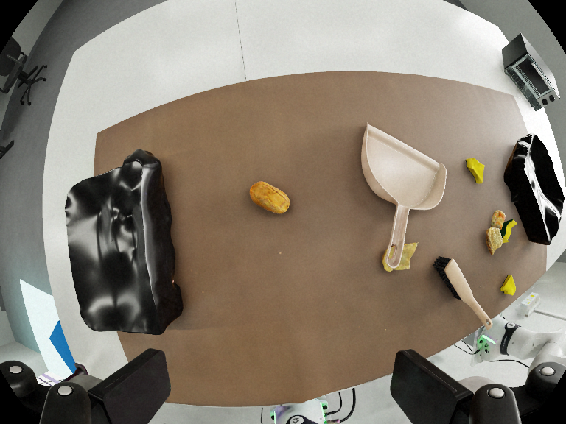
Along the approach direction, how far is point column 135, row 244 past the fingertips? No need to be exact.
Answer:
Approximately 29 centimeters
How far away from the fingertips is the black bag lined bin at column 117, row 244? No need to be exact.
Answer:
Approximately 44 centimeters
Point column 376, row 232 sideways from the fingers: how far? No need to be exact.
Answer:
Right 20 centimeters
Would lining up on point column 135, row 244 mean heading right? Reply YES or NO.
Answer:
NO
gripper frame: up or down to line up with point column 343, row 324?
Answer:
Down
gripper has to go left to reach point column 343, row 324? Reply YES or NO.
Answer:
NO
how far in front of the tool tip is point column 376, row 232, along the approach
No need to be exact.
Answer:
Approximately 37 centimeters
